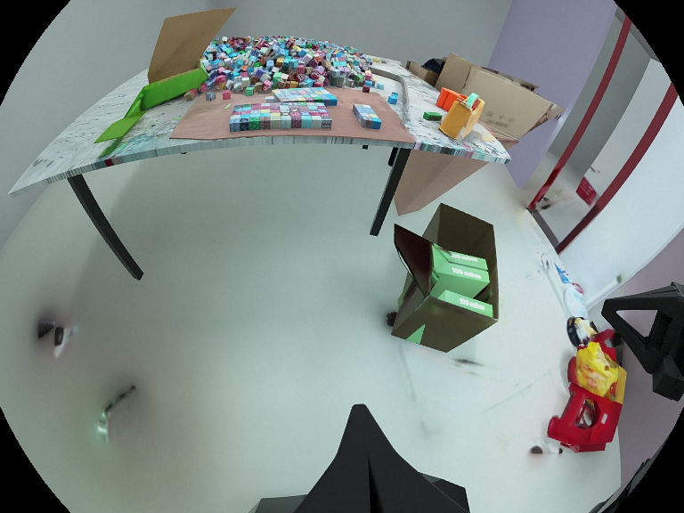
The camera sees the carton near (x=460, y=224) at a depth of 0.989 meters.
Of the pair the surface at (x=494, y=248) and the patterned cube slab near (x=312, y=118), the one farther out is the surface at (x=494, y=248).
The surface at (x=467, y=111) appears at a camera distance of 0.519 meters.
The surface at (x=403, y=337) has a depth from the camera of 0.931 meters.
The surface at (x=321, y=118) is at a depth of 0.463 meters.
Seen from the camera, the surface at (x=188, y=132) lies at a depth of 0.416 meters.
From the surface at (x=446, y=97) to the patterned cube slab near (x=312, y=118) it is 0.543 meters.
